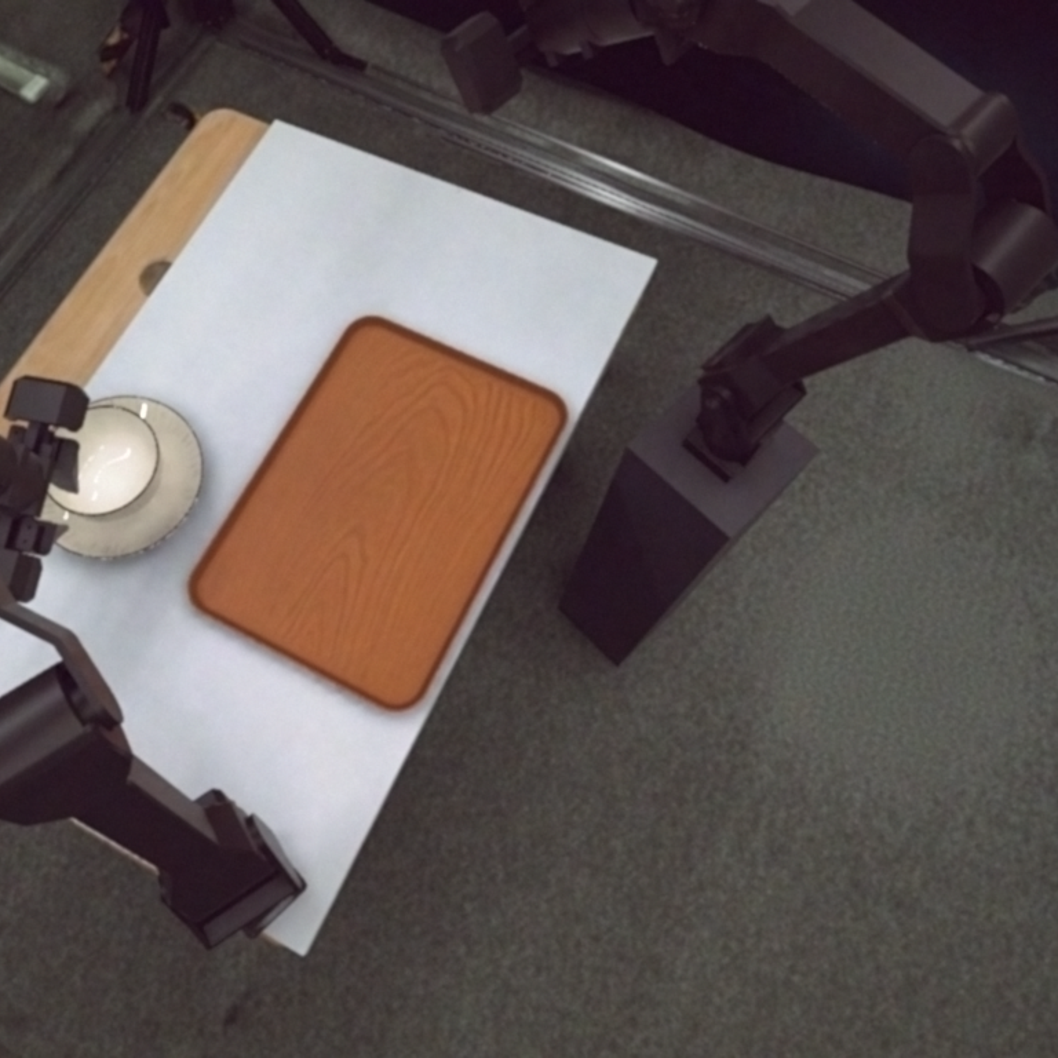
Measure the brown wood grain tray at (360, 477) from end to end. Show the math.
Real span ≈ 37.6 cm
Edges: (293, 662), (457, 350)
Span in the image = √((457 − 293)² + (662 − 350)²) = 352 px
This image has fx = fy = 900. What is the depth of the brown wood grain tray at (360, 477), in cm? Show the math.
Distance = focal length × real span / span in the image = 900 × 37.6 / 352 = 96.1 cm
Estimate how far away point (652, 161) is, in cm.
186.7
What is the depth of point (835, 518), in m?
1.57
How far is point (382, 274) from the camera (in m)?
1.02
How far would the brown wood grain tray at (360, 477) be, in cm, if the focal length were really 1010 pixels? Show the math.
Distance = focal length × real span / span in the image = 1010 × 37.6 / 352 = 107.9 cm
